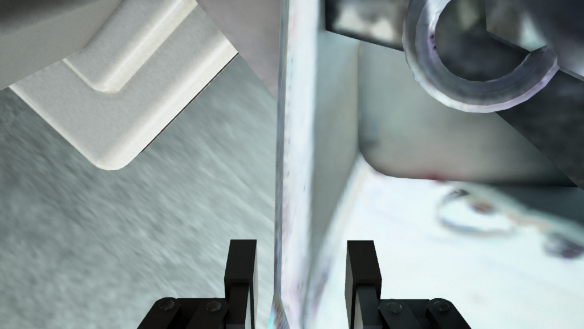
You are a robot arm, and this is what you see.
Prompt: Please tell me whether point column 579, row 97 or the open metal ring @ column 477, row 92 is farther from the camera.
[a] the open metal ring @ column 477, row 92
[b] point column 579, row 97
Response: b

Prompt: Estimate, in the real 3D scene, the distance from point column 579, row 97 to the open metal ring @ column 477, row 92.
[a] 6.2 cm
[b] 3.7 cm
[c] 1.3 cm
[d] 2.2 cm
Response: b

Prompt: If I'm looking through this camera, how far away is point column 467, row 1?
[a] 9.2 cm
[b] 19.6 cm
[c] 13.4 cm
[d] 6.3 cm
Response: c

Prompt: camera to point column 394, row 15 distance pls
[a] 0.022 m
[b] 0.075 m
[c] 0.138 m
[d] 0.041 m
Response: c

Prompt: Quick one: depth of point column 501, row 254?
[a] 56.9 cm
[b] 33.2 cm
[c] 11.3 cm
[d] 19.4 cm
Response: d

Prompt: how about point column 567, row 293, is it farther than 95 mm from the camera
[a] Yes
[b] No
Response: a

